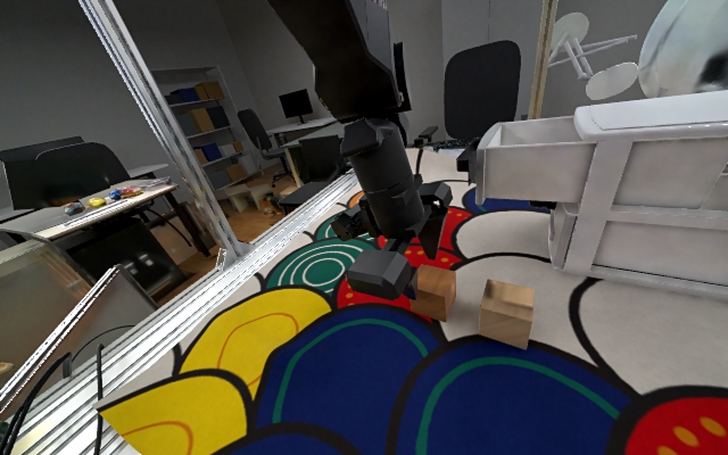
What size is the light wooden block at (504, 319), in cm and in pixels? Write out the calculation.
Actual size ~ 6.8 cm
Opposite edges: (500, 341), (512, 284)
Size in the image = sqrt((512 - 500)**2 + (341 - 284)**2) = 58 px
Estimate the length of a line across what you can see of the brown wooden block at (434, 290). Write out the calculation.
Actual size ~ 6.9 cm
Opposite edges: (427, 316), (441, 268)
Size in the image = sqrt((441 - 427)**2 + (316 - 268)**2) = 50 px
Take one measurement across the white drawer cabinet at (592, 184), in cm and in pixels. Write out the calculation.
Actual size ~ 24.4 cm
Opposite edges: (592, 104), (592, 277)
Size in the image = 277 - 104 = 173 px
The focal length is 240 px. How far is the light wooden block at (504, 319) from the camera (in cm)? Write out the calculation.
Depth = focal length * actual size / size in the image = 240 * 6.8 / 58 = 28.1 cm
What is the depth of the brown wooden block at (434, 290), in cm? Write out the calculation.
Depth = focal length * actual size / size in the image = 240 * 6.9 / 50 = 33.1 cm
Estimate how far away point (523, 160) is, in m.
0.321
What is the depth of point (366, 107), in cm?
20.5
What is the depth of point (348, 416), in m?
0.252
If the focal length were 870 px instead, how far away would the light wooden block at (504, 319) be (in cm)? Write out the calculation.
Depth = focal length * actual size / size in the image = 870 * 6.8 / 58 = 102.0 cm
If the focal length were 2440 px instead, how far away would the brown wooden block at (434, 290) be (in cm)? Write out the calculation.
Depth = focal length * actual size / size in the image = 2440 * 6.9 / 50 = 336.7 cm
